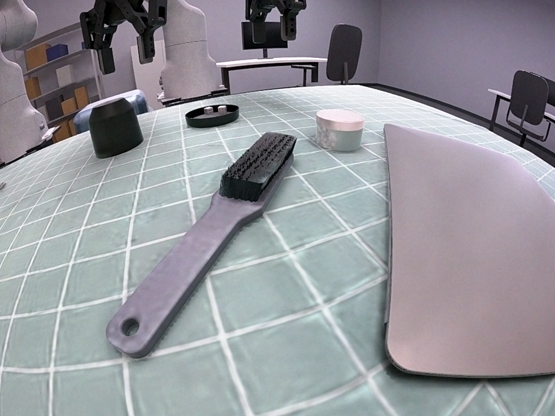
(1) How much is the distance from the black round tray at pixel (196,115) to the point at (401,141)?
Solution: 30.8 centimetres
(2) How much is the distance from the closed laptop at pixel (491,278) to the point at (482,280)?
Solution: 0.7 centimetres
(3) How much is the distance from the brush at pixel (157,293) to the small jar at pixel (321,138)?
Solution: 21.4 centimetres
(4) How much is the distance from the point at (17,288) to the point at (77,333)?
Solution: 8.3 centimetres
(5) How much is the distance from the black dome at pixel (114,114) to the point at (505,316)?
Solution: 39.2 centimetres
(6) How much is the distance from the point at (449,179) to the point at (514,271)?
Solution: 10.0 centimetres
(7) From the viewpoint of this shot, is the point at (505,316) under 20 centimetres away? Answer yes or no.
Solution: yes
